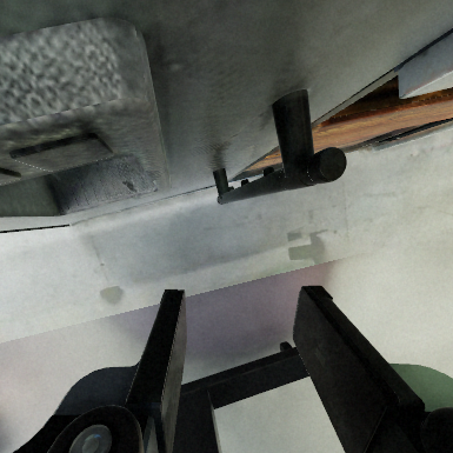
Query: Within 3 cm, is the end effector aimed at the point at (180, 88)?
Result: no
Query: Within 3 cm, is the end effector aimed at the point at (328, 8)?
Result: no
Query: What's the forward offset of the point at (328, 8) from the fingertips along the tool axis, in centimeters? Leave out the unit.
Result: 0.7
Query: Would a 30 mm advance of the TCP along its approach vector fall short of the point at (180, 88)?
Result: no
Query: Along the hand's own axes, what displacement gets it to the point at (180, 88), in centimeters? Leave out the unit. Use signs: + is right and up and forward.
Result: (-1.9, 6.9, 1.9)
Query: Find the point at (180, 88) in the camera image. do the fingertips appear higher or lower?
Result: lower
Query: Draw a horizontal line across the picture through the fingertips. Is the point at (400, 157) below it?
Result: no
